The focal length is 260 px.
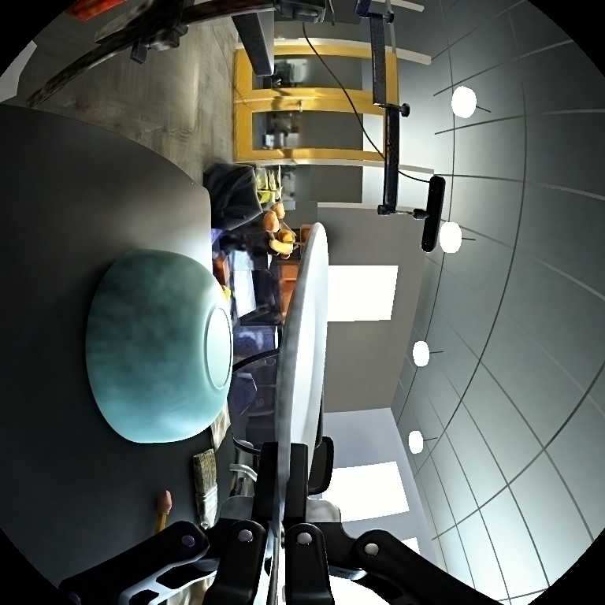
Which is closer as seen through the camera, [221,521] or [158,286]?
[221,521]

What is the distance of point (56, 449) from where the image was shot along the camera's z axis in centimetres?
7.8

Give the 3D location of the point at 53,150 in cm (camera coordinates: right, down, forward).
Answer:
(-13.6, -8.4, 7.7)

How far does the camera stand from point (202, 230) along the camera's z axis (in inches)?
13.25

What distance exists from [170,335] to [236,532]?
11.5 cm

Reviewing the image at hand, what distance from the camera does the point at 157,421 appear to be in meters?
0.14

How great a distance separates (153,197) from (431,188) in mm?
502

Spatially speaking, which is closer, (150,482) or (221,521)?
(221,521)

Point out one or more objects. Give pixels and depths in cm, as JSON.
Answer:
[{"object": "yellow pencil", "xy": [165, 508], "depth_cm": 15.6}, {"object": "paintbrush", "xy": [207, 483], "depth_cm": 25.9}, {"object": "white plate", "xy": [293, 416], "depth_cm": 14.4}, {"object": "light teal bowl", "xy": [154, 358], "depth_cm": 13.2}]

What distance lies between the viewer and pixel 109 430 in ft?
0.43

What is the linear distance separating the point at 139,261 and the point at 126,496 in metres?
0.18

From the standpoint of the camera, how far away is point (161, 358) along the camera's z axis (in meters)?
0.14

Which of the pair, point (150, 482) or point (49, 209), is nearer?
point (49, 209)

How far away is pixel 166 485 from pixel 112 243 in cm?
22.5

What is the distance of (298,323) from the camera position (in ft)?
0.28

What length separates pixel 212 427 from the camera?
1.085 feet

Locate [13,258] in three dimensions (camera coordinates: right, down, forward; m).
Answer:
(-0.135, -0.020, 0.065)

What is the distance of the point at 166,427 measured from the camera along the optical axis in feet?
0.47
